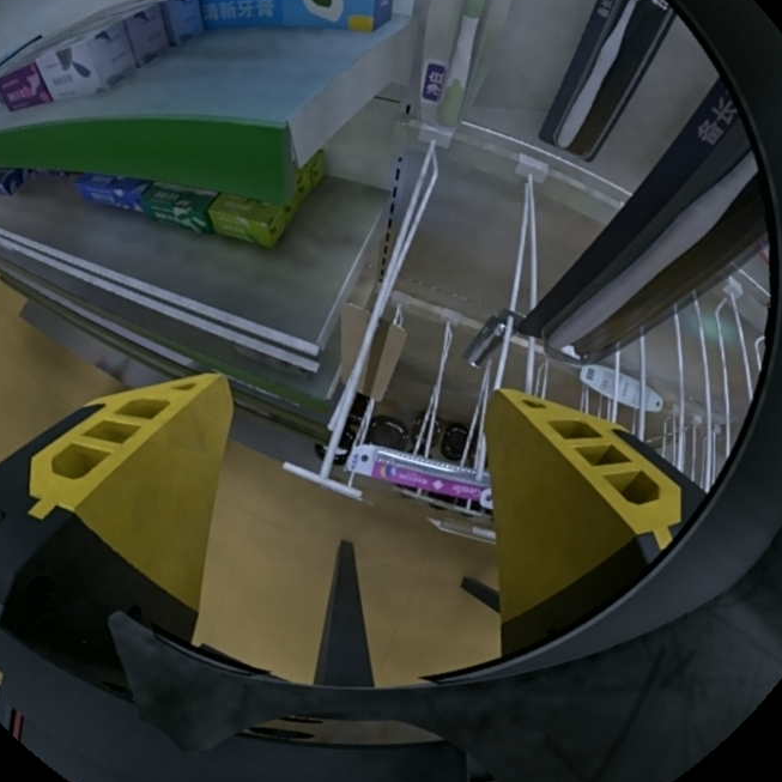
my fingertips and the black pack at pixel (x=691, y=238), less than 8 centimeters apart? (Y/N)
N
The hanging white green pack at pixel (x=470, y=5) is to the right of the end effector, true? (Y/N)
Y
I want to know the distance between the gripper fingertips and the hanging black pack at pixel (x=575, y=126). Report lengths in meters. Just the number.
0.282
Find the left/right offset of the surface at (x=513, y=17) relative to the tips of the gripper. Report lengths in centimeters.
right by 12.0
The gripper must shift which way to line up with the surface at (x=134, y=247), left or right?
left
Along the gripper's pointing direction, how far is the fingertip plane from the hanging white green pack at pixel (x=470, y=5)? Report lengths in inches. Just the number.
6.3
